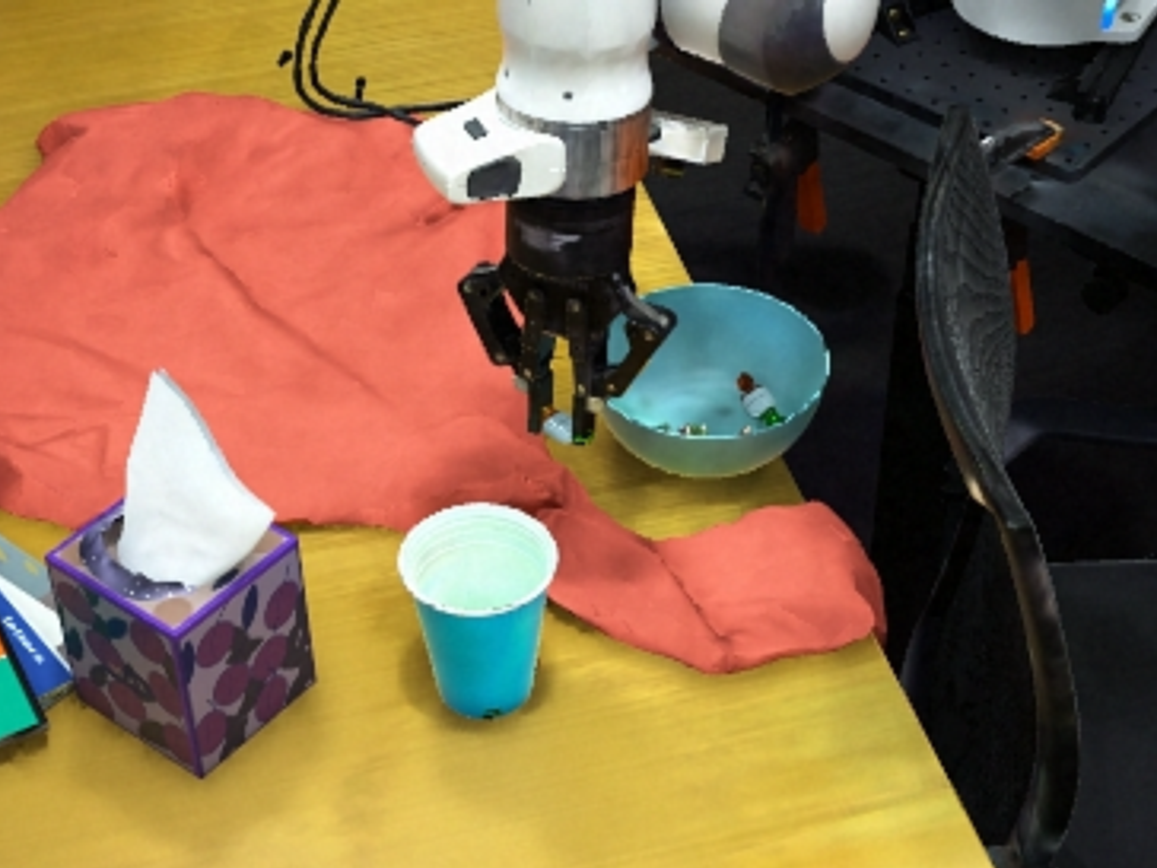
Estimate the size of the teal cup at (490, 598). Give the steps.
Actual size ≈ 13.2 cm
Edge pixels: (460, 505), (524, 701)
Apparent size = √((524 - 460)² + (701 - 505)²) = 206 px
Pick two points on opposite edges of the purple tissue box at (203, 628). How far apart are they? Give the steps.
Actual size ≈ 15.5 cm
Edge pixels: (70, 660), (307, 604)
Apparent size = √((307 - 70)² + (660 - 604)²) = 244 px
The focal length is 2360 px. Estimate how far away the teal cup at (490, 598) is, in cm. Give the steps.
Depth = focal length · actual size / apparent size = 2360 · 13.2 / 206 = 151.2 cm
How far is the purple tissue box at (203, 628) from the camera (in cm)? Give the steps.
Depth = focal length · actual size / apparent size = 2360 · 15.5 / 244 = 149.9 cm
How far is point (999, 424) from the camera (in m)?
1.754
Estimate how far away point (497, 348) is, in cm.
142.7
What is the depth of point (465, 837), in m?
1.437
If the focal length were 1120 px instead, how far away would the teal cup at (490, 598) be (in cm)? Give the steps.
Depth = focal length · actual size / apparent size = 1120 · 13.2 / 206 = 71.8 cm
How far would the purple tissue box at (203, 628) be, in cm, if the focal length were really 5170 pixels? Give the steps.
Depth = focal length · actual size / apparent size = 5170 · 15.5 / 244 = 328.4 cm
